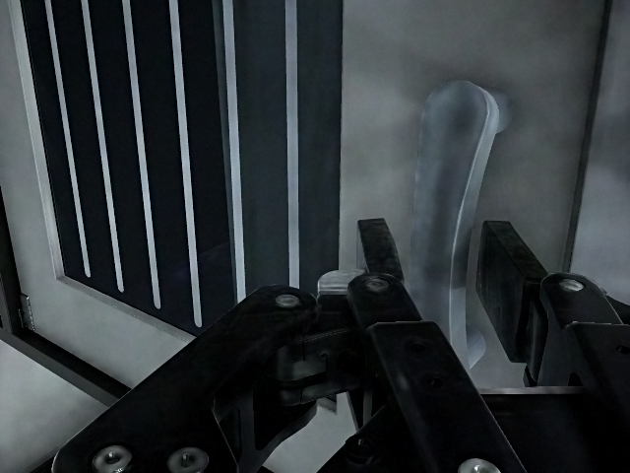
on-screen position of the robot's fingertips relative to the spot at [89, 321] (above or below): above
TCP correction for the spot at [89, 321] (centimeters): 16.4 to the left; 12.0 down
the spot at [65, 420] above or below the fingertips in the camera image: below
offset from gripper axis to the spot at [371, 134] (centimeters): 1.2 to the left; 2.1 up
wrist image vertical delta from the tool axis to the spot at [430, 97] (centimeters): 4.1 up
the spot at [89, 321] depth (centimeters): 36.7
